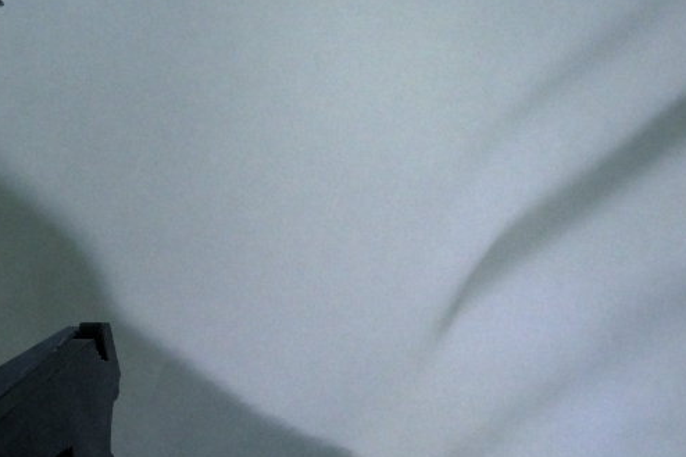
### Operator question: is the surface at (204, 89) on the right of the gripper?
No

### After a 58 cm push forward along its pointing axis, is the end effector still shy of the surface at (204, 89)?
No

